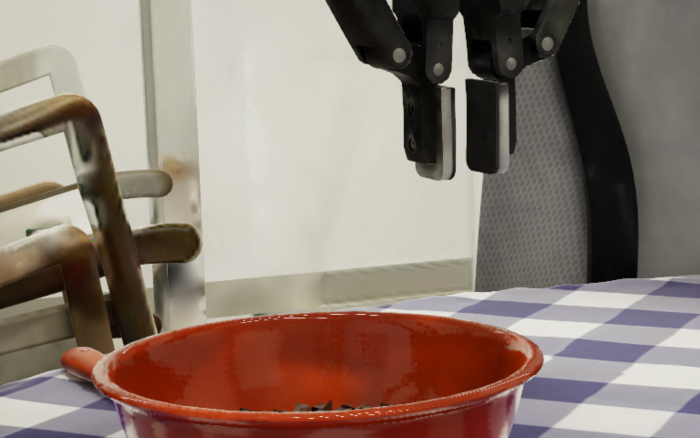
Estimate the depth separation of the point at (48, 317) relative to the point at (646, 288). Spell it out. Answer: Thirty-nine inches.
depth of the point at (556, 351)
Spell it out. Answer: Thirty-four inches.
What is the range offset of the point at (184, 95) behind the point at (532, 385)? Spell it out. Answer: Seventy-one inches.
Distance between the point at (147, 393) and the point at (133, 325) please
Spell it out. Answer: Fifty-five inches.
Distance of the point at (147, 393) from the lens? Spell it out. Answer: Twenty-six inches.
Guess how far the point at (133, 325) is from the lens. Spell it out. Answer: Eighty inches.
